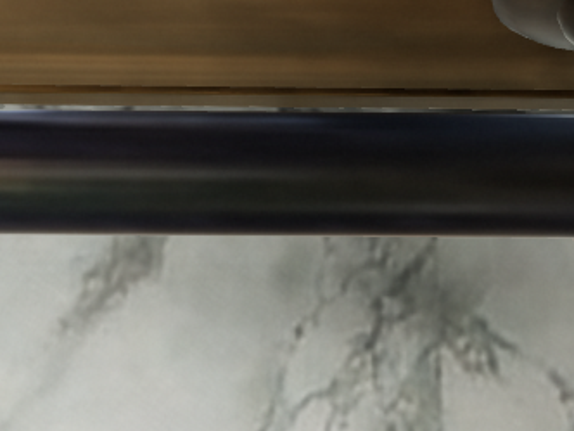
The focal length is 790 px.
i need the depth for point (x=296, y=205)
Its depth is about 5.3 inches.

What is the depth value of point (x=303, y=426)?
That's 8.3 inches.

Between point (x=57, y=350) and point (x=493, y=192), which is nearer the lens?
Should be point (x=493, y=192).

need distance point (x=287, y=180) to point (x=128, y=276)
Estimated: 4.0 inches.

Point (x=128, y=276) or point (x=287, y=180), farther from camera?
Point (x=128, y=276).

